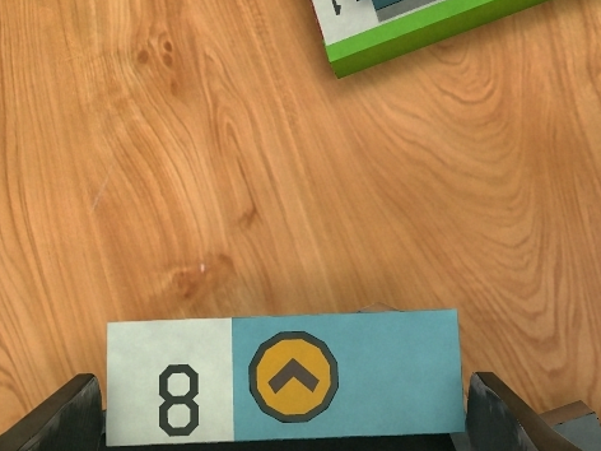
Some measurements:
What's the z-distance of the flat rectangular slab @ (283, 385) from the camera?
~12.3cm.
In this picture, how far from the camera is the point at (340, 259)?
~21.7cm.
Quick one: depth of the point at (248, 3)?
~23.3cm.
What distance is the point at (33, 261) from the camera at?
~24.5cm.
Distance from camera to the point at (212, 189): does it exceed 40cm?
No.
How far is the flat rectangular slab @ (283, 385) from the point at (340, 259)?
~9.7cm.
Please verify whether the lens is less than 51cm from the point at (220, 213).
Yes.
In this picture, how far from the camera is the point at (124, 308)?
~23.4cm.
